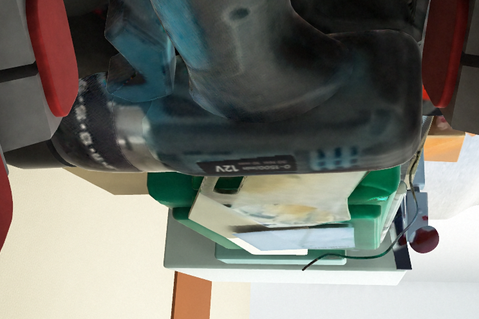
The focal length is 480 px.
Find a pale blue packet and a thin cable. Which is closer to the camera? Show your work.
Pale blue packet: pixel (303, 236), depth ≈ 64.3 cm
Thin cable: pixel (412, 190), depth ≈ 75.1 cm
Compare the depths: 64.3 < 75.1
Answer: pale blue packet
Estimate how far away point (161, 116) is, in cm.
19.8
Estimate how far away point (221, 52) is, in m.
0.143
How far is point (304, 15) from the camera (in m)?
0.200
